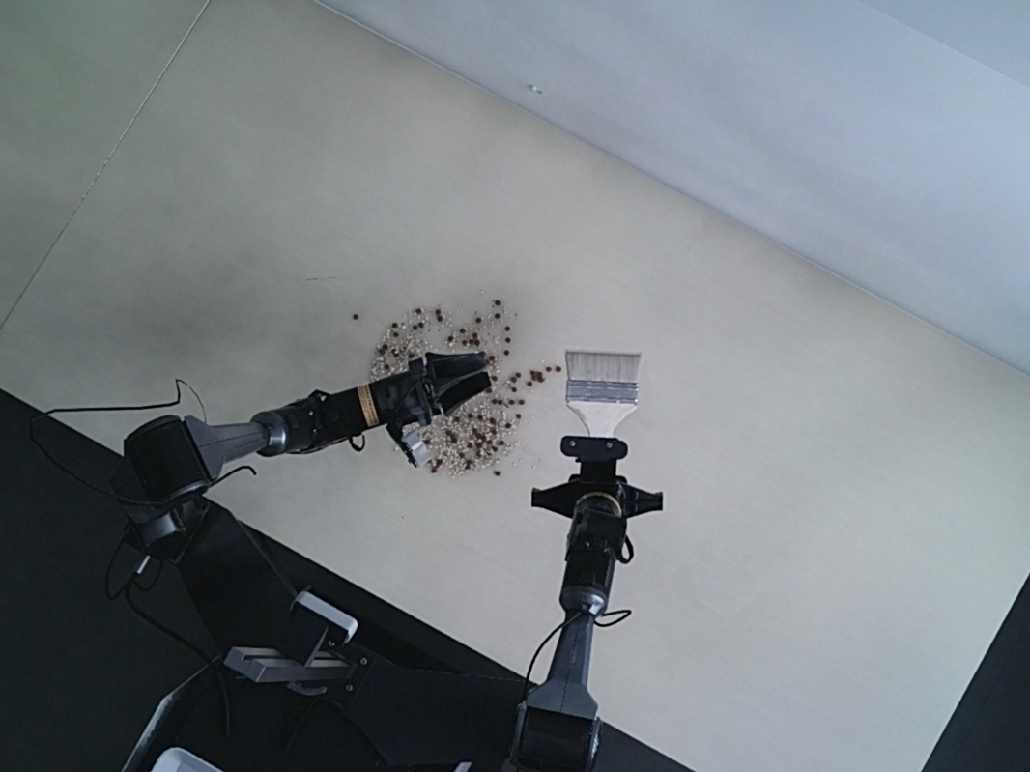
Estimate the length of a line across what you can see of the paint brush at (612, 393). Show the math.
Physical span ≈ 9.3 cm
Edges: (566, 391), (637, 395)
Span in pixels = √((637 - 566)² + (395 - 391)²) = 71 px
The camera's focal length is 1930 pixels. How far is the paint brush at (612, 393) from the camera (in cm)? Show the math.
Depth = focal length × physical span / span in pixels = 1930 × 9.3 / 71 = 252.8 cm
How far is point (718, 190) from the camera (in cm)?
262.9
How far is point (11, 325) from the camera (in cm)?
272.6
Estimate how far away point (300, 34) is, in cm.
278.9
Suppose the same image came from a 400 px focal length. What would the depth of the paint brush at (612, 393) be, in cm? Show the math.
Depth = focal length × physical span / span in pixels = 400 × 9.3 / 71 = 52.4 cm
